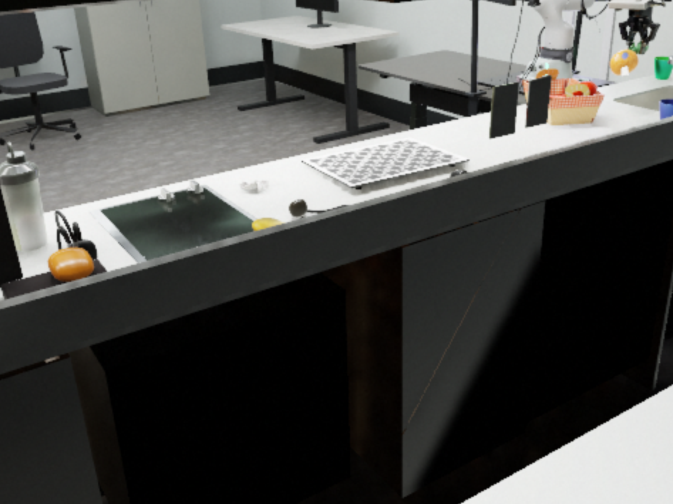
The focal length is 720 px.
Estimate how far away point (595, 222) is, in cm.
202.0
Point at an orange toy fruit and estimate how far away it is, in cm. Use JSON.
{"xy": [622, 67], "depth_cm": 239.8}
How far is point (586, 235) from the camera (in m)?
2.018
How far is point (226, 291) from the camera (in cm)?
138.6
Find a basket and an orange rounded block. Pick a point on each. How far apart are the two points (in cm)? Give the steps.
Basket: pixel (588, 107), depth ≈ 230.9 cm
Orange rounded block: pixel (77, 268), depth ≈ 138.8 cm
Difference across the image ≈ 139.9 cm
Depth difference = 230.9 - 138.8 = 92.1 cm
Distance = √(difference across the image² + depth difference²) = √(139.9² + 92.1²) = 167.5 cm
